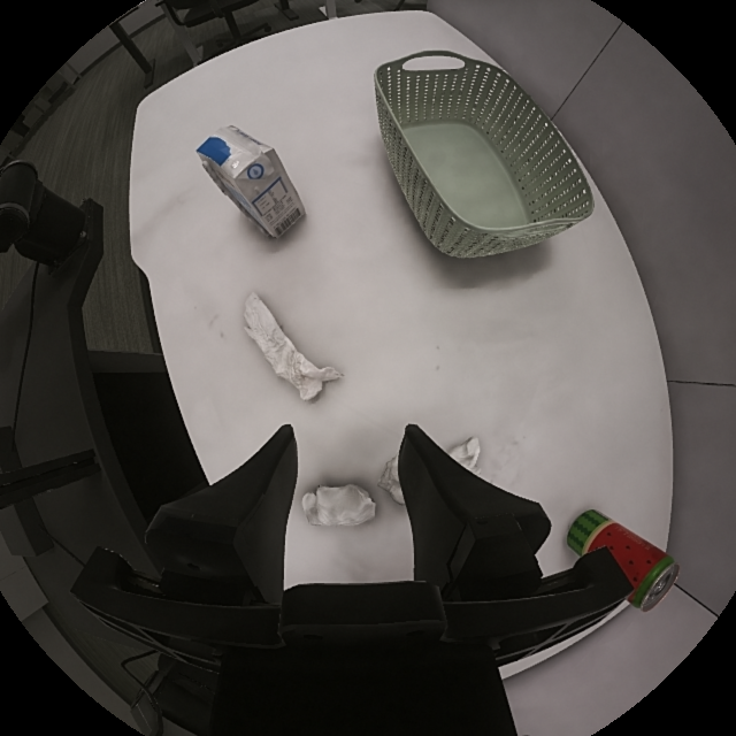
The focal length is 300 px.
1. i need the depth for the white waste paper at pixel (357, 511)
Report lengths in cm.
23.8
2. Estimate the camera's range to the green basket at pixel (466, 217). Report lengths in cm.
25.7
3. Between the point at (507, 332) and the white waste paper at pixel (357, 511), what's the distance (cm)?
21.5
